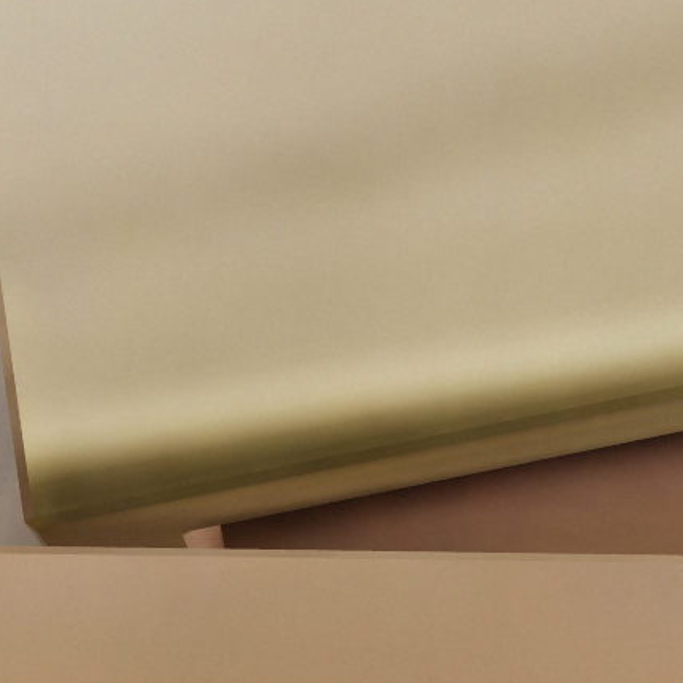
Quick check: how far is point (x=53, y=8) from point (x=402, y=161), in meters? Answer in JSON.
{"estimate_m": 0.022}
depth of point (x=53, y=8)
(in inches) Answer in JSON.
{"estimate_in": 4.0}
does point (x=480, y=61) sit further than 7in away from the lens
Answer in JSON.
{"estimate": false}
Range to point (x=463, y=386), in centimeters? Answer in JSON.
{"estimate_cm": 9.3}
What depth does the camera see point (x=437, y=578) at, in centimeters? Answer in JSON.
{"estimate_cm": 8.9}
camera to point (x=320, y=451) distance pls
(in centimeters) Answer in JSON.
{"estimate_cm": 9.2}
